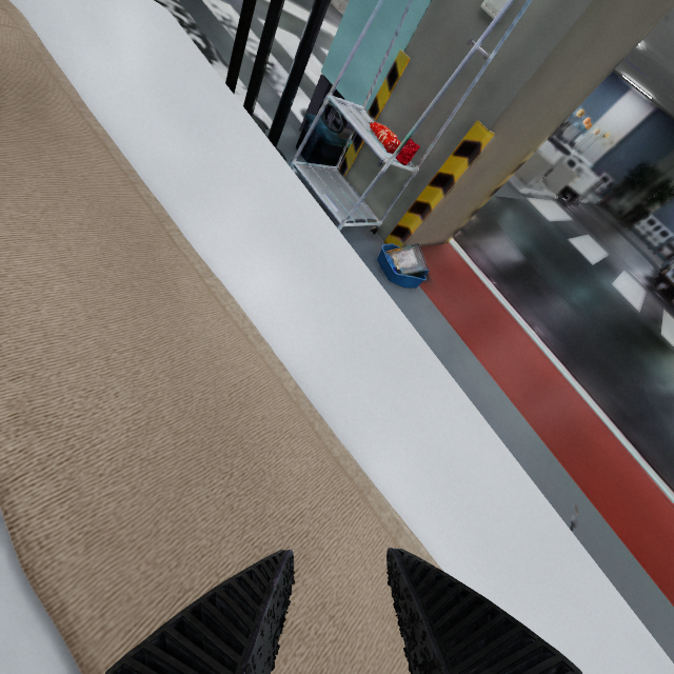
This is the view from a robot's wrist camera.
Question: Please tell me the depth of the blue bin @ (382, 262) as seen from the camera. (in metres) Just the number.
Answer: 1.928

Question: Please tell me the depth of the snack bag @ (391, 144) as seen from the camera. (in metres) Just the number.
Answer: 1.720

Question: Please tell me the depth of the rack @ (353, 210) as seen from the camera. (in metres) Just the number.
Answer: 1.771

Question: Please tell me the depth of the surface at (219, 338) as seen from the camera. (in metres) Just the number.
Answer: 0.238

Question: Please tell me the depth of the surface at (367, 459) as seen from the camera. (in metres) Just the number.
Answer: 0.247

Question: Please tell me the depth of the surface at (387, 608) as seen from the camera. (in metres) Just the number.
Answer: 0.193

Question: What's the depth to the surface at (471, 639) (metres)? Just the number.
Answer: 0.071

